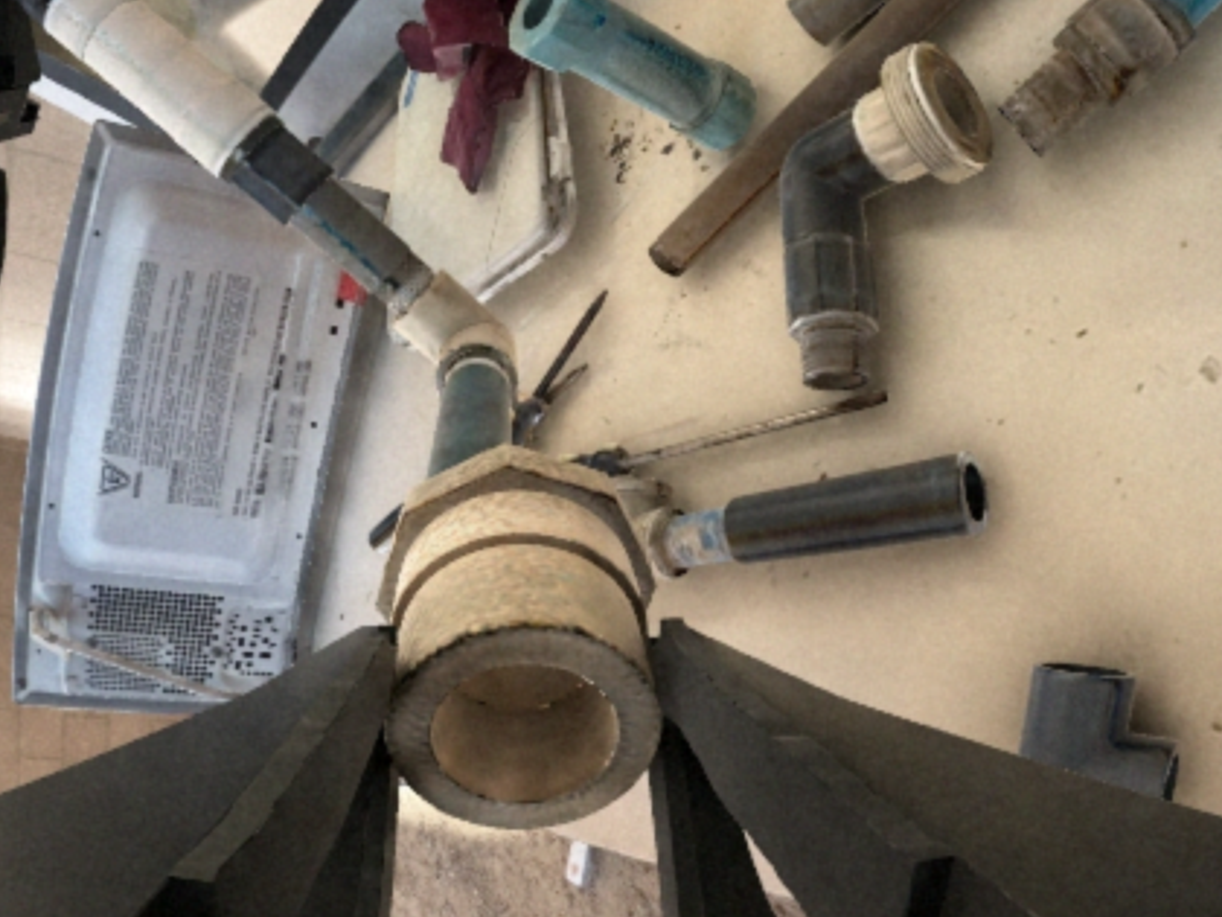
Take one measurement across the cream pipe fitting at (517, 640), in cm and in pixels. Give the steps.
Actual size ≈ 5.1 cm
Edge pixels: (512, 445), (522, 829)
Size in pixels = √((522 − 512)² + (829 − 445)²) = 384 px
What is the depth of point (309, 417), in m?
0.638
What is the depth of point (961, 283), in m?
0.253
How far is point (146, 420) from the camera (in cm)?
55.1
